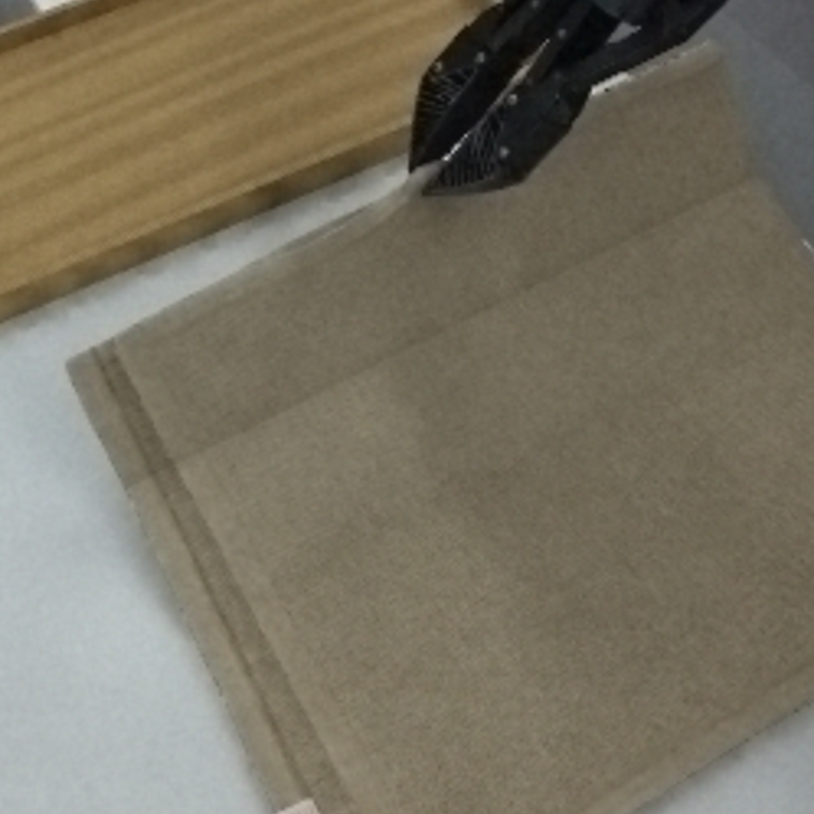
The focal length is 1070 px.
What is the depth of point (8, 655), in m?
0.554
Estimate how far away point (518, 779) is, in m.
0.478
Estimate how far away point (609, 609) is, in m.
0.520
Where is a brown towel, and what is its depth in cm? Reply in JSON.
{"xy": [498, 639], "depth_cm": 51.6}
